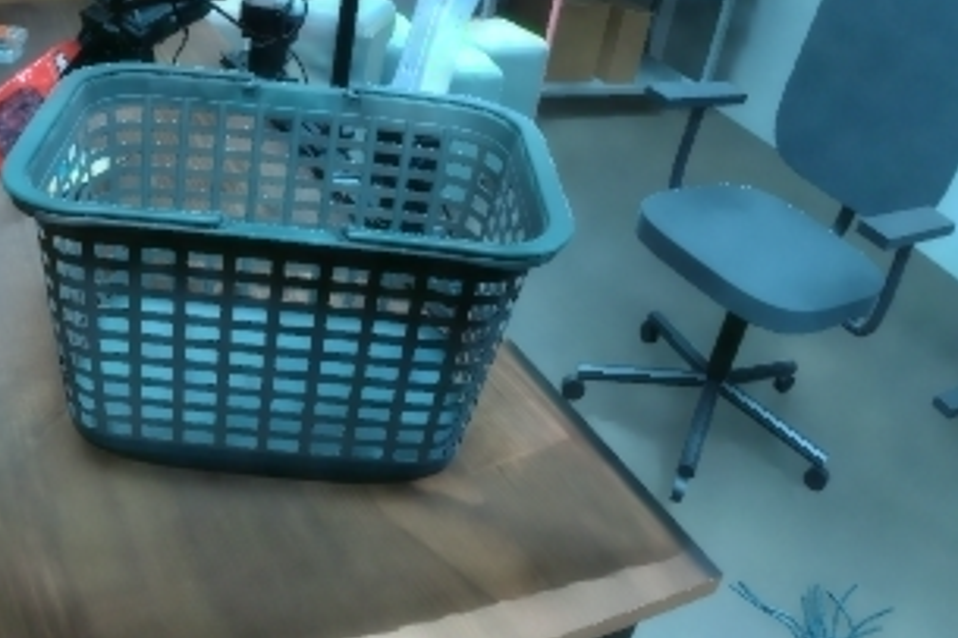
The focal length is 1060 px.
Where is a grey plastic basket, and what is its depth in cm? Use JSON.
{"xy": [224, 385], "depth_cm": 84.8}
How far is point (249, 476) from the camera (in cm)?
93.9
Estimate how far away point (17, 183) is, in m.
0.728
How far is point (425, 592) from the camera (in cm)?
86.3
